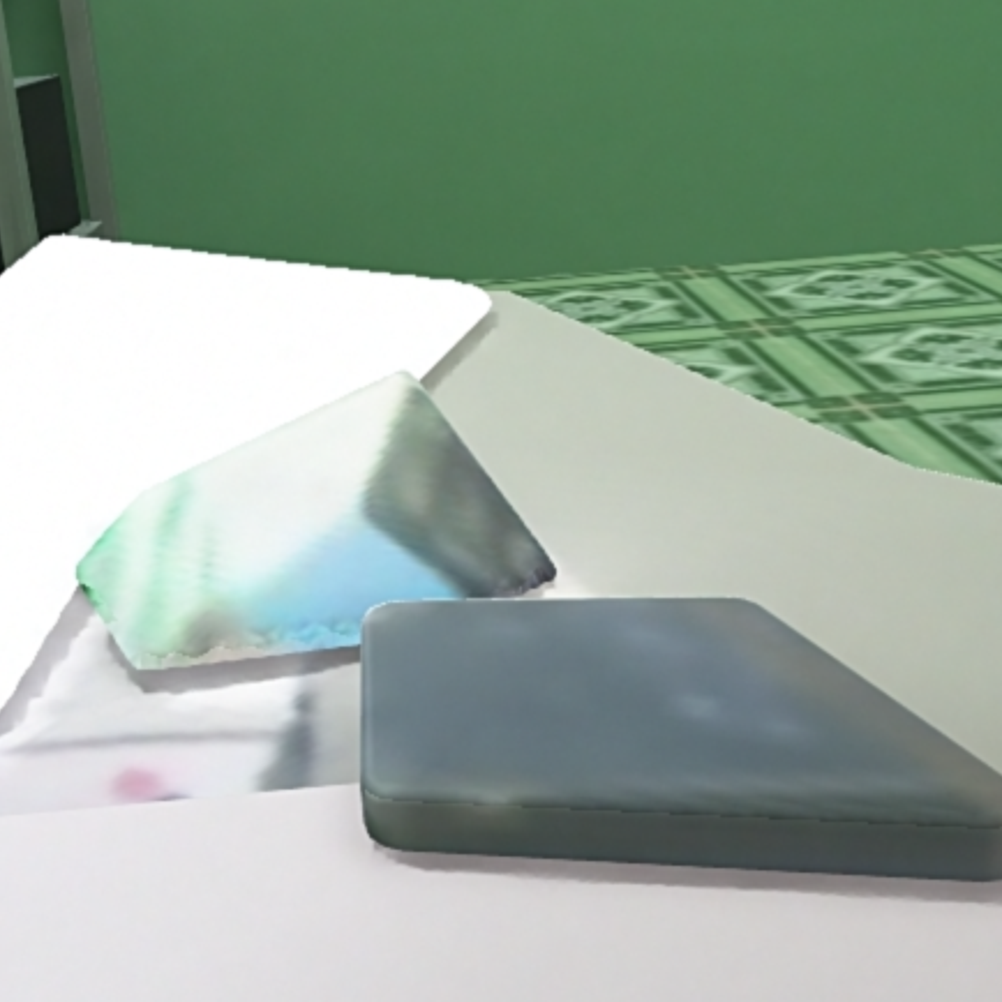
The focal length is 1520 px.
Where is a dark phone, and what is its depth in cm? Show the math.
Pixel: (569, 737)
Edge pixels: (360, 712), (957, 745)
Size in the image = √((957 - 360)² + (745 - 712)²) = 598 px
Actual size ≈ 10.1 cm
Distance from the camera = focal length · actual size / size in the image = 1520 · 10.1 / 598 = 25.7 cm
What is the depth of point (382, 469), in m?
0.421
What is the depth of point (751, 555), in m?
0.393
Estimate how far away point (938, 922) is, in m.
0.223
